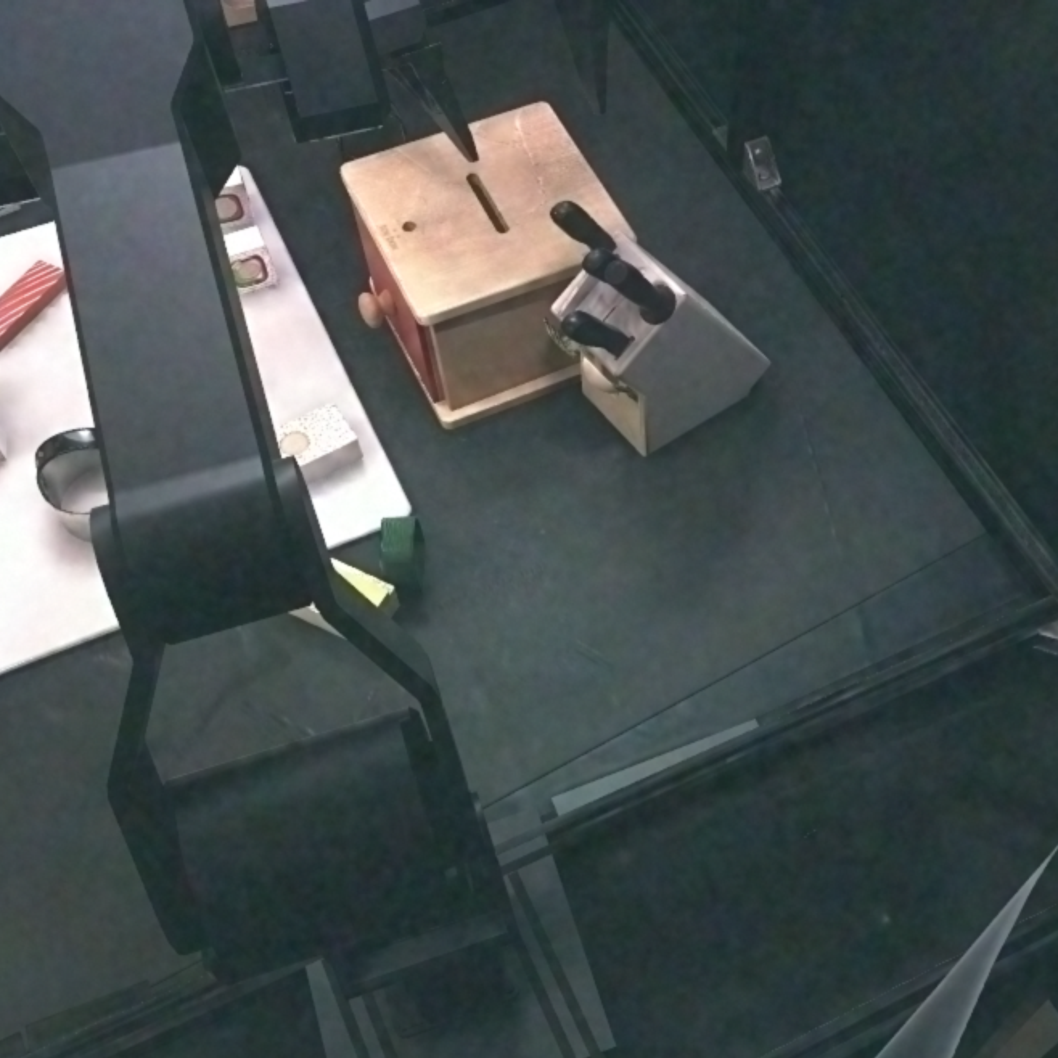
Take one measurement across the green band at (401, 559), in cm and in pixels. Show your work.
Actual size: about 4.8 cm
Edges: (401, 516), (401, 593)
Apparent size = 593 - 516 = 77 px
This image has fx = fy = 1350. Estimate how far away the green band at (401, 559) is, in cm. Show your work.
Depth = focal length * actual size / apparent size = 1350 * 4.8 / 77 = 84.2 cm
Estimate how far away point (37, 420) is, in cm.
90.2
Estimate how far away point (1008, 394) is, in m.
0.84
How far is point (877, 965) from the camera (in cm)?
73.8
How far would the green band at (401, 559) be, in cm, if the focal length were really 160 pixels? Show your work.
Depth = focal length * actual size / apparent size = 160 * 4.8 / 77 = 10.0 cm
